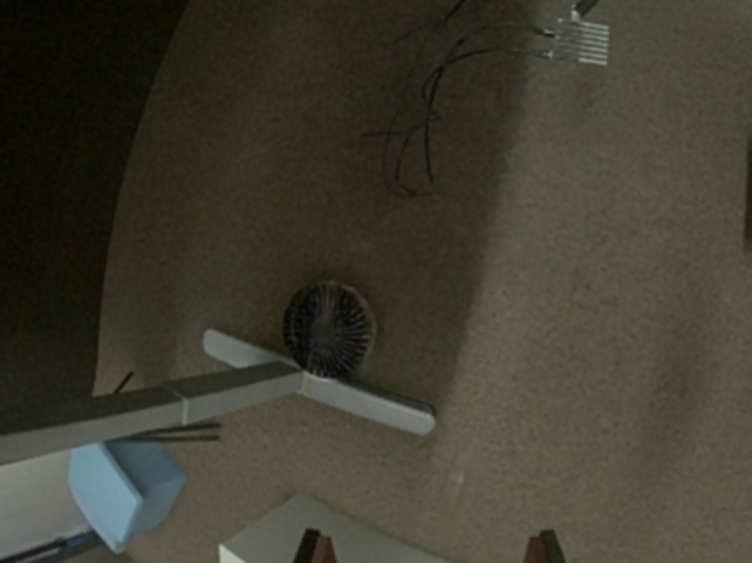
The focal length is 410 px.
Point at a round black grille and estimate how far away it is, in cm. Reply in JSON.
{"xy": [330, 347], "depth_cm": 81.7}
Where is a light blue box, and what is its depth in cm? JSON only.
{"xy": [121, 473], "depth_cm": 81.8}
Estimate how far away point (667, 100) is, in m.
0.743
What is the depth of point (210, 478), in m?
1.002
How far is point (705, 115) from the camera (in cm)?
71.6
